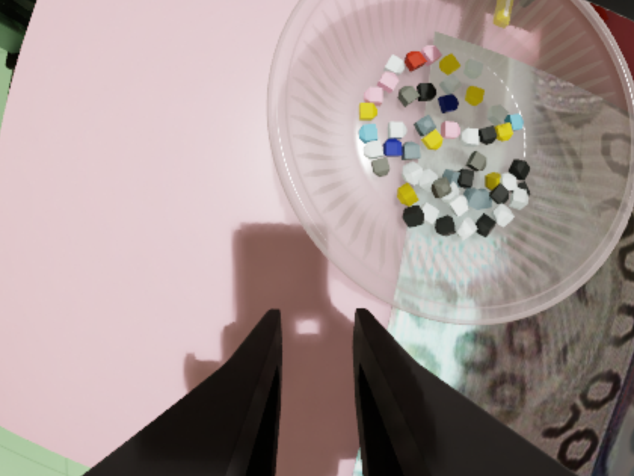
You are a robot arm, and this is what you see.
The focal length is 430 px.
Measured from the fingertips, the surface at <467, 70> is 15.7 cm away.
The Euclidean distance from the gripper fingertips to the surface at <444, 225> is 10.7 cm.
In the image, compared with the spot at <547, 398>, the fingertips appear higher.
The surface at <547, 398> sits 19.1 cm from the gripper's fingertips.
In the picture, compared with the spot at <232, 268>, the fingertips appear lower.
